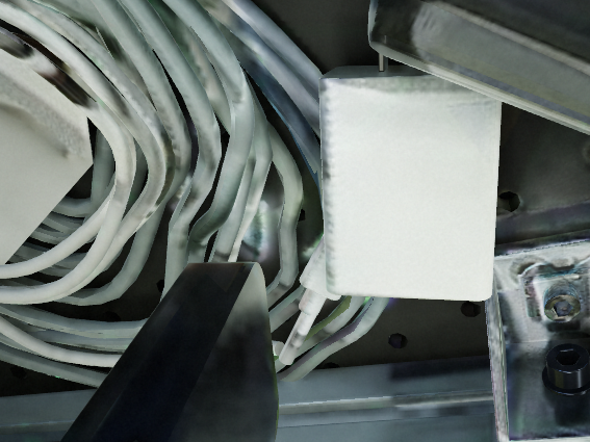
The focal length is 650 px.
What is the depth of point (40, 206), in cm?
17.1
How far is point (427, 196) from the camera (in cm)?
13.4
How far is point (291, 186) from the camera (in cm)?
16.4
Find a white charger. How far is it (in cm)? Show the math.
Position in the image: (390, 144)
Endpoints: (321, 172), (497, 180)
Size in the image = √((497 - 321)² + (180 - 172)²) = 176 px
Actual size ≈ 3.6 cm
Depth = focal length · actual size / size in the image = 650 · 3.6 / 176 = 13.3 cm
